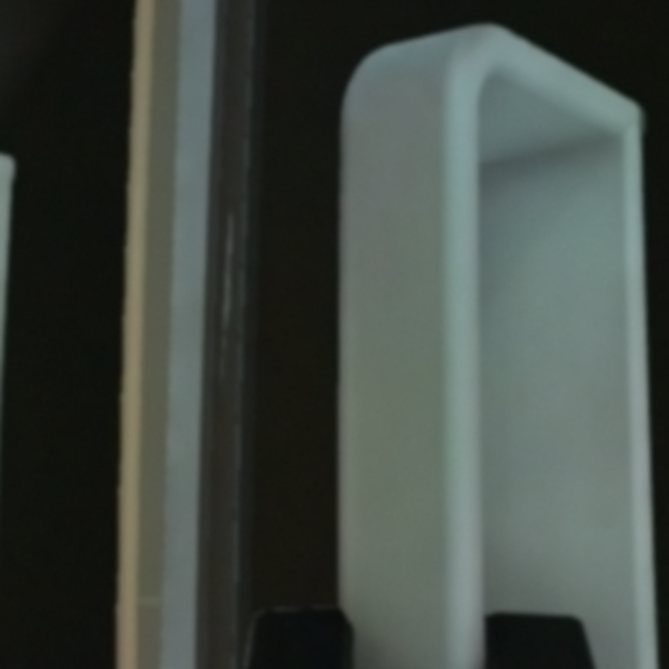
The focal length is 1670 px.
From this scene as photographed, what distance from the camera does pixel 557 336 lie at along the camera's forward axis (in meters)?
0.159

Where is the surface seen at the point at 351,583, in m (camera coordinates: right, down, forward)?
(0.001, 0.020, 0.131)

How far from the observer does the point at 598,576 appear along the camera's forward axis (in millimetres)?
153

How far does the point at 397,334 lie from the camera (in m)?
0.132

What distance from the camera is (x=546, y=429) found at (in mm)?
158

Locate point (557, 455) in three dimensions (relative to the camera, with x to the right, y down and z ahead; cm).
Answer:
(2.1, 1.2, 15.7)

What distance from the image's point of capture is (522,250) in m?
0.163

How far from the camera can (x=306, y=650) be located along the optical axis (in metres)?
0.126

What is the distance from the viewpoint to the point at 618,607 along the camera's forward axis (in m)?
0.151

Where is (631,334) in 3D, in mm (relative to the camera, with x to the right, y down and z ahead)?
(28, 0, 155)

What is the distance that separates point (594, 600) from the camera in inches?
6.01

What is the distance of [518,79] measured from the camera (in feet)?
0.469
